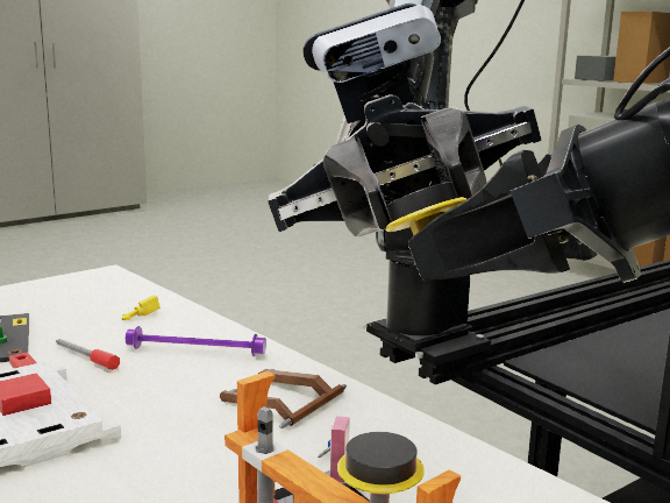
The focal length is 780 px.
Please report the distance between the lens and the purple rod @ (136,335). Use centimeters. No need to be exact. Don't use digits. Ninety-four centimetres.
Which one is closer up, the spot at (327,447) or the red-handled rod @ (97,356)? The spot at (327,447).
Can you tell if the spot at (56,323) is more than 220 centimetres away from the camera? No.
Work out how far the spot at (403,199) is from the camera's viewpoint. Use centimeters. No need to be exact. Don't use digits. Thirty-eight centimetres.
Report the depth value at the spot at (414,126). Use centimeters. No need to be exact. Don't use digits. Forty-six centimetres.
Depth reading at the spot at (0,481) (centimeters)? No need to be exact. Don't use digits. Sixty-seven centimetres.
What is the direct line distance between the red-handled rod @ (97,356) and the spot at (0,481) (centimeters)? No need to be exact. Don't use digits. Twenty-four centimetres.
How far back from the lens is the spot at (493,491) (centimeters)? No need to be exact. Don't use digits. Sixty-six centimetres.
